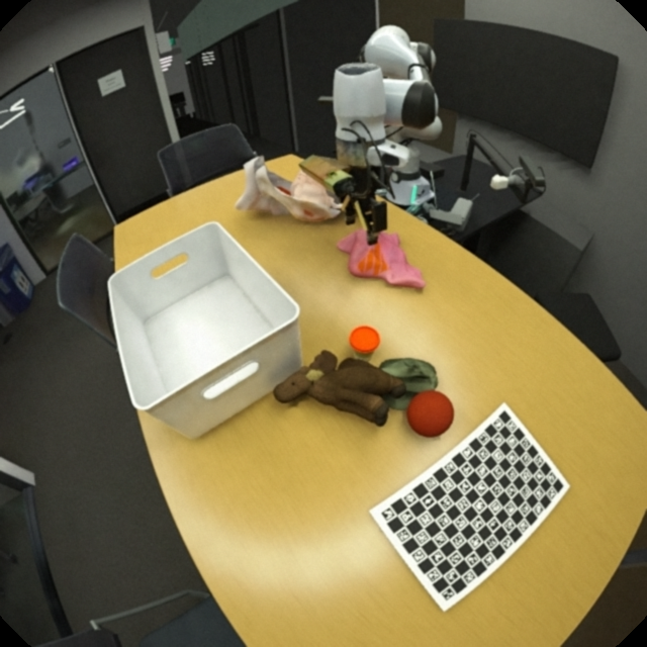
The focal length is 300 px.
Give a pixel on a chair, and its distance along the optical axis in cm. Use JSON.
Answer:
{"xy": [86, 305], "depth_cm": 68.5}

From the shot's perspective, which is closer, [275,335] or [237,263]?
[275,335]

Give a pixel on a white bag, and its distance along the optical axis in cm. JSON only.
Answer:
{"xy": [257, 195], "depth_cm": 84.8}

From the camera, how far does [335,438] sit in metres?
0.477

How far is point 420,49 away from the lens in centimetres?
54.3

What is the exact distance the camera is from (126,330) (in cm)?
49.7

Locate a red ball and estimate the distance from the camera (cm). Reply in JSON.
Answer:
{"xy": [427, 422], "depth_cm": 42.3}

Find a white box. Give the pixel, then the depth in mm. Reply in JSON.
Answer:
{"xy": [232, 344], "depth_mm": 610}

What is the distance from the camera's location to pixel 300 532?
37.9cm

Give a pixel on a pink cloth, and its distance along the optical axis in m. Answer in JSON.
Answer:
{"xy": [369, 258], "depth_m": 0.680}

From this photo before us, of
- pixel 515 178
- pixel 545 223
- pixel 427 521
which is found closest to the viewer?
pixel 427 521

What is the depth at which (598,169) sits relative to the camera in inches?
45.13

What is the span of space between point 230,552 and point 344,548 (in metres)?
0.176

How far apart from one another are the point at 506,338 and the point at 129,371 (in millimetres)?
730

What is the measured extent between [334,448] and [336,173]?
446 millimetres

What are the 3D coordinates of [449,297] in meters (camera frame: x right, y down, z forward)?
(0.295, -0.060, 0.660)

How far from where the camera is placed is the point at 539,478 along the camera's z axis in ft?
1.240

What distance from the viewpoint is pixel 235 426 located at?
1.635 ft

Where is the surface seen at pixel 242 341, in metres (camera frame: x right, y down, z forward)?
(-0.170, 0.037, 0.613)

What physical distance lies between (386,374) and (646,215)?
6.861 ft

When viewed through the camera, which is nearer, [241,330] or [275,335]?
[275,335]

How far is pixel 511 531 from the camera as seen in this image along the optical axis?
0.333m
